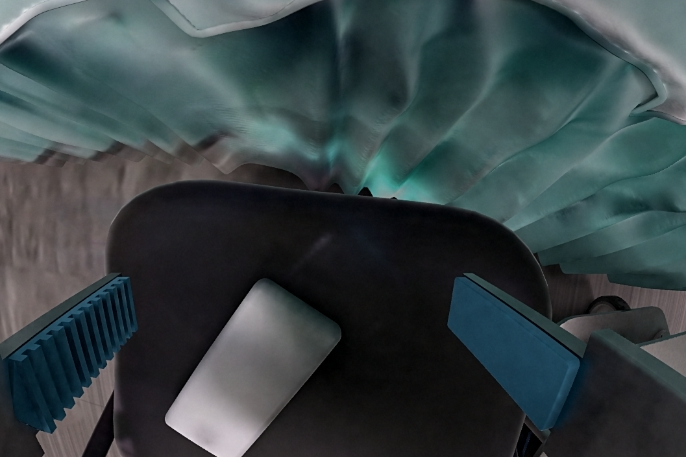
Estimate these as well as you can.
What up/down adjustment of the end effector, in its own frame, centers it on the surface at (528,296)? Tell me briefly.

Go 2.3 inches down.

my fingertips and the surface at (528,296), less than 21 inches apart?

Yes.

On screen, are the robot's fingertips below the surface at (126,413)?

No.

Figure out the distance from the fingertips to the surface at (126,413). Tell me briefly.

10.9 inches from the fingertips.

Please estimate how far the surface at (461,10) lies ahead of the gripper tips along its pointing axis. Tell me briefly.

About 2.8 inches, forward only.

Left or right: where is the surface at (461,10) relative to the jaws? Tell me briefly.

Going by the photo, right.

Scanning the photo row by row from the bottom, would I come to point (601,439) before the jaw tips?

Yes.

